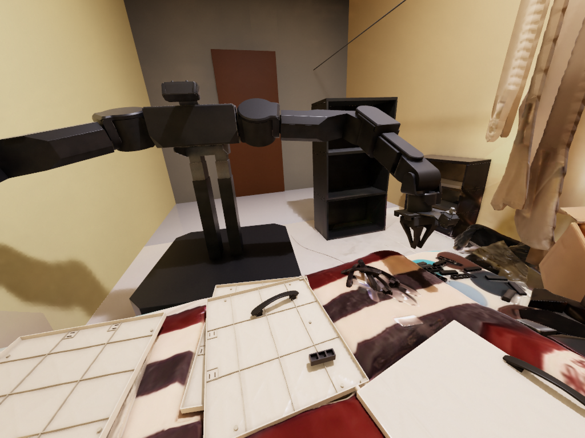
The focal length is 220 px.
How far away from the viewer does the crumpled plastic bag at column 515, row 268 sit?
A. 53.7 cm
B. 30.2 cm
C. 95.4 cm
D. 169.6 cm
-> C. 95.4 cm
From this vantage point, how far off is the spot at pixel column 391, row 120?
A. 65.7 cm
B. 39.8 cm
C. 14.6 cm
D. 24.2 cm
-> A. 65.7 cm
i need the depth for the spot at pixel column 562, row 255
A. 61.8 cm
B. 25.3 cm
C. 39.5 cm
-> A. 61.8 cm
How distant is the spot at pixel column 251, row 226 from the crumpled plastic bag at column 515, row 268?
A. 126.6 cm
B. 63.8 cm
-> A. 126.6 cm
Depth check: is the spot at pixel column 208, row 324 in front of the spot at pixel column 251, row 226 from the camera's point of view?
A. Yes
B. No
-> A. Yes
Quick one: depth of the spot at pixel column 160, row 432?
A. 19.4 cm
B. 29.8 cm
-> B. 29.8 cm
